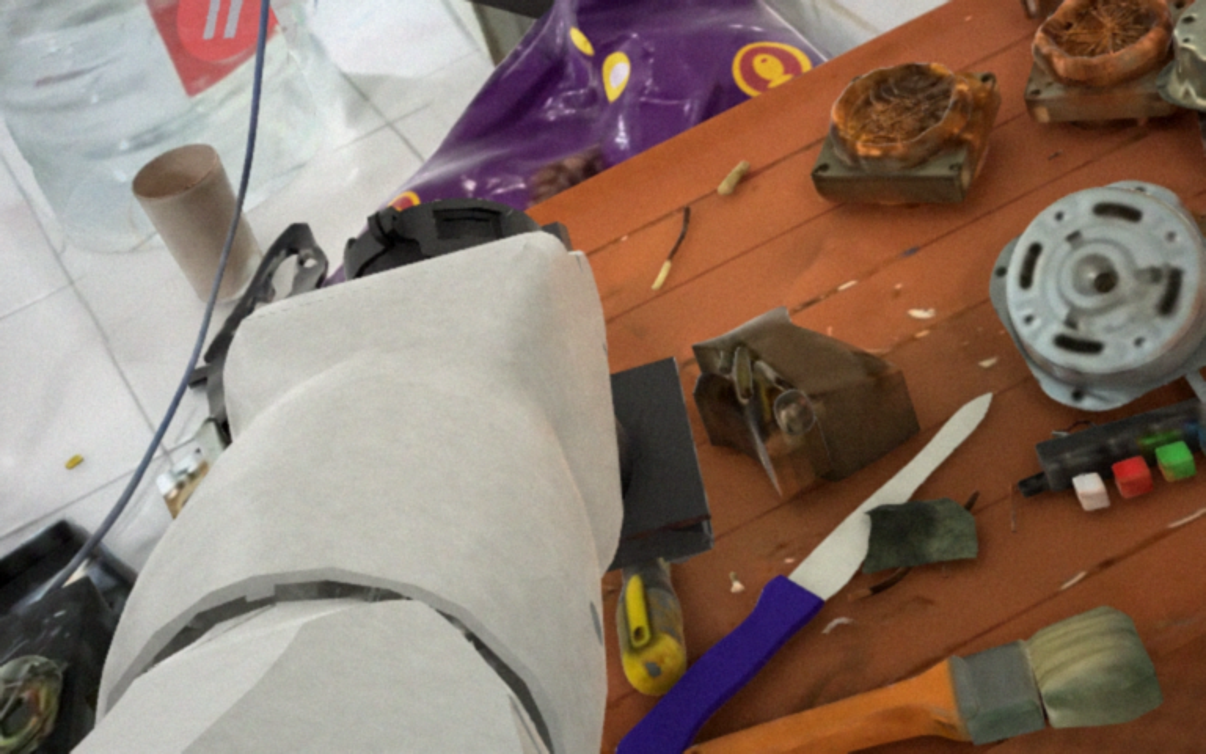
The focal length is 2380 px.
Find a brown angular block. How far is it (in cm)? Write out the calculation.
Pixel: (746, 399)
Endpoints: (764, 313), (839, 482)
Size in the image = √((839 − 764)² + (482 − 313)²) = 185 px
Actual size ≈ 8.2 cm
Depth = focal length × actual size ÷ size in the image = 2380 × 8.2 ÷ 185 = 105.5 cm
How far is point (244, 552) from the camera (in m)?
0.465
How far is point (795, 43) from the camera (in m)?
1.885
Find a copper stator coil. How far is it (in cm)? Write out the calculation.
Pixel: (894, 129)
Endpoints: (829, 128), (987, 141)
Size in the image = √((987 − 829)² + (141 − 128)²) = 159 px
Actual size ≈ 7.7 cm
Depth = focal length × actual size ÷ size in the image = 2380 × 7.7 ÷ 159 = 115.3 cm
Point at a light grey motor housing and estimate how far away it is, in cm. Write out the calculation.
Pixel: (1109, 333)
Endpoints: (1061, 198), (1156, 387)
Size in the image = √((1156 − 1061)² + (387 − 198)²) = 212 px
Actual size ≈ 8.8 cm
Depth = focal length × actual size ÷ size in the image = 2380 × 8.8 ÷ 212 = 98.8 cm
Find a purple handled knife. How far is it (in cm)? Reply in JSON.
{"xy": [685, 717], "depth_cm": 93.4}
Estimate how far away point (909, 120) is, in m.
1.162
